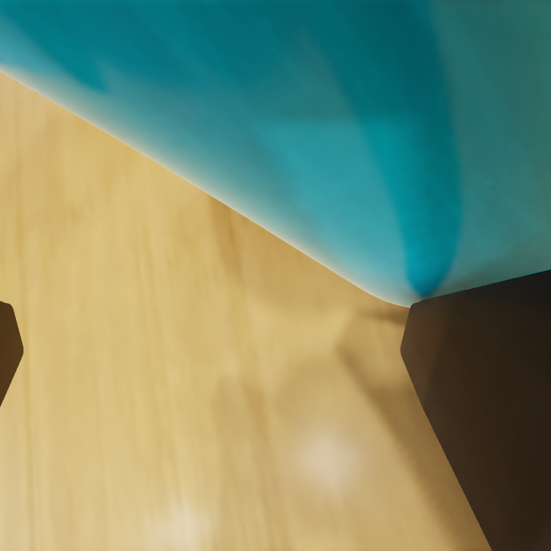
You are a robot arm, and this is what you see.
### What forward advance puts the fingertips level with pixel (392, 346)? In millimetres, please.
Still 23 mm.

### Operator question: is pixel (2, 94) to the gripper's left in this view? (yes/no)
Yes.

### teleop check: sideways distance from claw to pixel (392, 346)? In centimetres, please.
Around 4.4 cm right.

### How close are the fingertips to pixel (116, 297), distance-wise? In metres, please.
Pixel (116, 297) is 0.141 m away.

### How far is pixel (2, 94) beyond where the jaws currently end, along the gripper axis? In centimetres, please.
Close to 30.7 cm.

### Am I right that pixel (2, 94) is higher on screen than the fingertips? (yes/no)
Yes.

